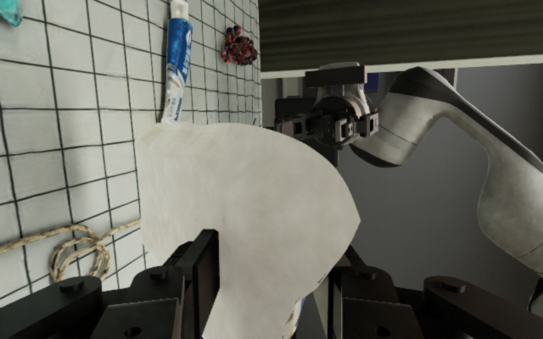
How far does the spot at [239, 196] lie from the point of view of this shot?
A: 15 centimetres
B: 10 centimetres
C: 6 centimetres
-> B: 10 centimetres
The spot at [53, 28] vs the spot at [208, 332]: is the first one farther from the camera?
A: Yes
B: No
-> A: Yes
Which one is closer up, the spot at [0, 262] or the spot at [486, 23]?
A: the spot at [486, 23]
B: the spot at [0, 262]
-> B: the spot at [0, 262]
